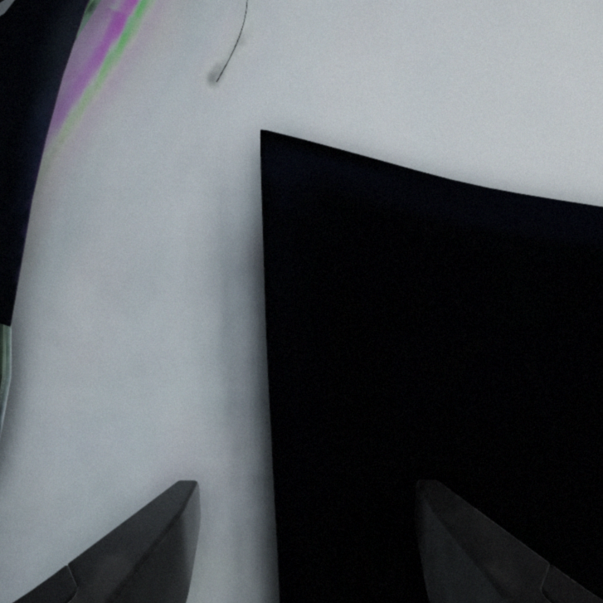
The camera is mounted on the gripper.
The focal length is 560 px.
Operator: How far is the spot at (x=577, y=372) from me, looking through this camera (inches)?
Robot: Looks like 5.8 in.
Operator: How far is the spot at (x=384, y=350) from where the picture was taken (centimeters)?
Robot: Roughly 13.6 cm.
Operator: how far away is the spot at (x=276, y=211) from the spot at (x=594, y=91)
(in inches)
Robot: Just about 4.8 in.
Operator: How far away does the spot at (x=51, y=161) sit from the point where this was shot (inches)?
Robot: Roughly 5.9 in.
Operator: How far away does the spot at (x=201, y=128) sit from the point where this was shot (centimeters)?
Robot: 15.9 cm.
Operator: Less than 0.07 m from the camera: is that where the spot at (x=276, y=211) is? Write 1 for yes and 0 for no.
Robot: 0
